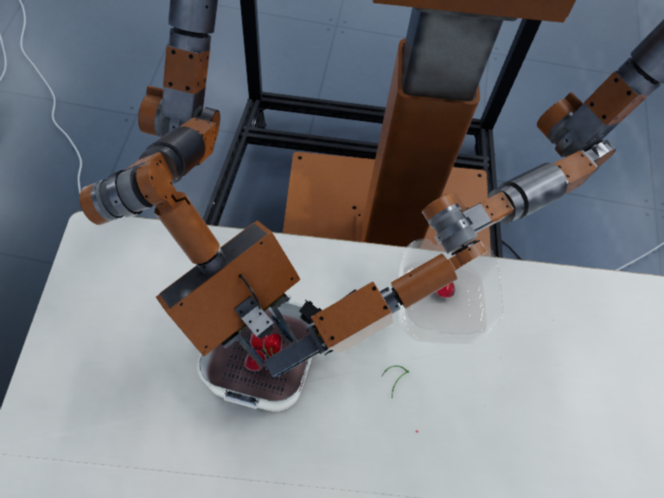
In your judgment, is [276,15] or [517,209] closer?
[517,209]

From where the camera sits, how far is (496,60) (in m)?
2.329

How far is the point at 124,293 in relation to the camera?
0.956 m

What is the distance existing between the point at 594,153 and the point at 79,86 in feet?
6.034

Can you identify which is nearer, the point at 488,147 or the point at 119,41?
the point at 488,147

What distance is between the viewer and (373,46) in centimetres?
232.8

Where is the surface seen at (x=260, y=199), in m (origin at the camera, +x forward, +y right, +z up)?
(1.972, -0.232, 0.162)

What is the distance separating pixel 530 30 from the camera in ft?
5.357

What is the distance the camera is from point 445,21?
882 mm

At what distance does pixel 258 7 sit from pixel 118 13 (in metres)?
0.537

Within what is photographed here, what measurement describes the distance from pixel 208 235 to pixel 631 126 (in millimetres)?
1995

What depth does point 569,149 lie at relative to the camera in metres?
0.940

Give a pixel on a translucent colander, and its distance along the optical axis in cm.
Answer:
(250, 399), 81.5 cm

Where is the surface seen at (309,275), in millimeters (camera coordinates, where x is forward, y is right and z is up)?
(990, -36, -43)

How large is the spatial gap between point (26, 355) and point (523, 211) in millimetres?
753

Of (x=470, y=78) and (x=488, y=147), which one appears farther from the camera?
(x=488, y=147)

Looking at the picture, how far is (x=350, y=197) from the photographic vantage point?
1.678 m

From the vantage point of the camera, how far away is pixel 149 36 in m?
2.283
